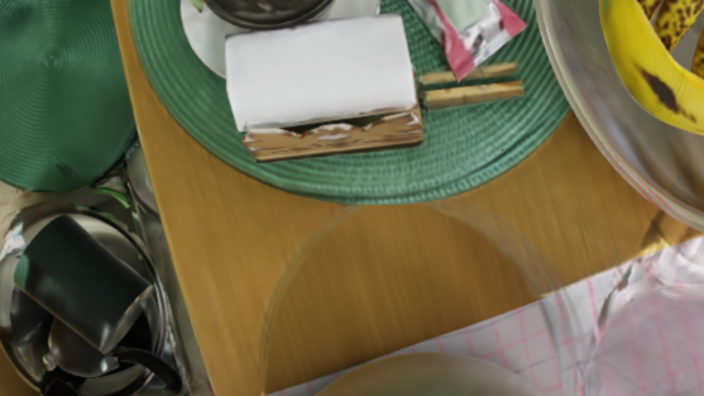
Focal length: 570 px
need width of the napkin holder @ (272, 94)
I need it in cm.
11.2
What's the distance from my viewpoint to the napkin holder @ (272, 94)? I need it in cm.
33.7
